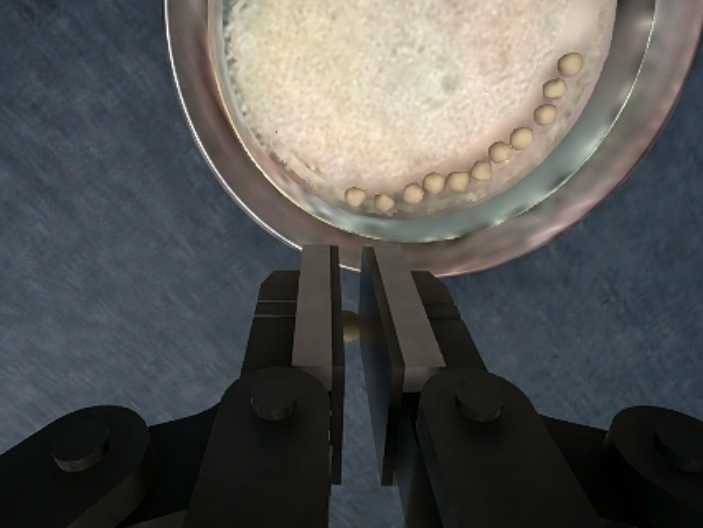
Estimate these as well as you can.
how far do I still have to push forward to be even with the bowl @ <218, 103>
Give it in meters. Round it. 0.06 m.
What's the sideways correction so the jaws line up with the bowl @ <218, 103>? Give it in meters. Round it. 0.03 m left.
